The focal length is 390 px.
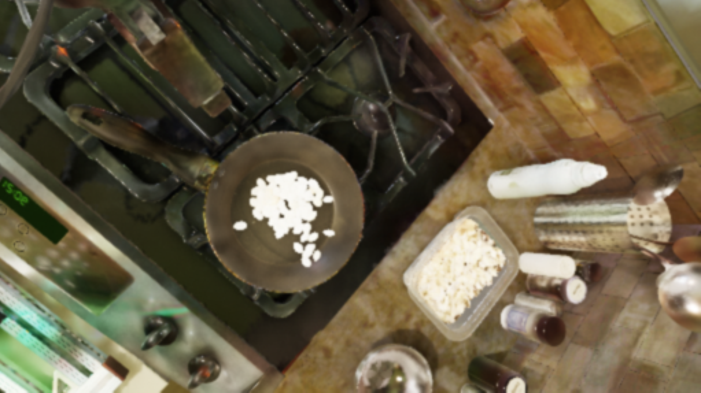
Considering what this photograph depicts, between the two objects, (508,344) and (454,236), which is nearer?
(454,236)

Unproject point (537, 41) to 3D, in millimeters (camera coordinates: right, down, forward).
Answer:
(277, -230, 584)

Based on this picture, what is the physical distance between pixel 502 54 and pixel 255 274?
1.683 ft

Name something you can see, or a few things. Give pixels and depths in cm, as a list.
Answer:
- spoon (671,174): 55.1 cm
- white seeds (264,201): 51.2 cm
- metal utensil holder (552,221): 70.9 cm
- black stove grate (379,25): 62.9 cm
- dark pan (254,159): 51.0 cm

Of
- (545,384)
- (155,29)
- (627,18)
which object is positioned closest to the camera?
(155,29)

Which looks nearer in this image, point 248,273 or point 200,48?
point 248,273

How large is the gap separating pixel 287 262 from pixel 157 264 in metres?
0.173

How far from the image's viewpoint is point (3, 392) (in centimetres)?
51.6

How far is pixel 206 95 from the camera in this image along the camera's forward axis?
0.908ft

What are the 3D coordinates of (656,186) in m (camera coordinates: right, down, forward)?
(0.438, -0.014, 0.565)

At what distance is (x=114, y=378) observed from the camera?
55.0 centimetres

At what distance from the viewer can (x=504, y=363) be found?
699mm

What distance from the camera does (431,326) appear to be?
0.659 m

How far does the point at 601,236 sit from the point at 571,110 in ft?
0.677

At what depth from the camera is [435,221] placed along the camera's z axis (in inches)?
26.60

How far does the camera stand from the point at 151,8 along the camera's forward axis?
0.242m

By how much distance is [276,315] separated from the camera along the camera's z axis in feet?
1.789

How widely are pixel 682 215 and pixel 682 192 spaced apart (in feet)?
0.178
